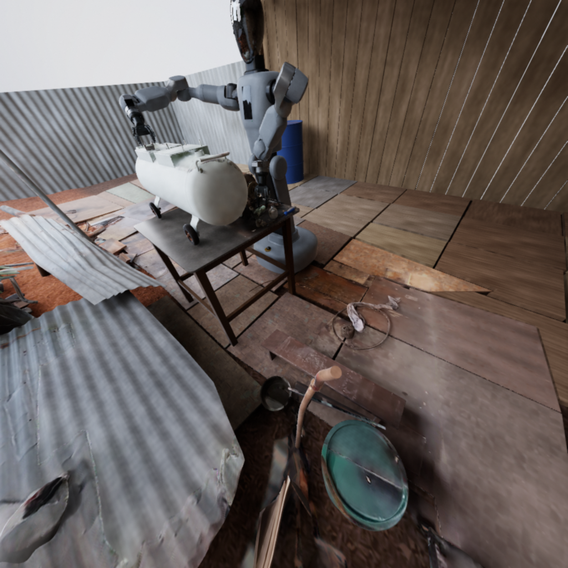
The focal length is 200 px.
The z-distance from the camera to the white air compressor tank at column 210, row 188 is 0.8 m.
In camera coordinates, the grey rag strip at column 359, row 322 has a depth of 1.5 m.
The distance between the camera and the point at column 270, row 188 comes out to 1.5 m.
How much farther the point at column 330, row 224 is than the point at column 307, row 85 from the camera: 1.8 m.
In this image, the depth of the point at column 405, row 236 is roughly 2.2 m.
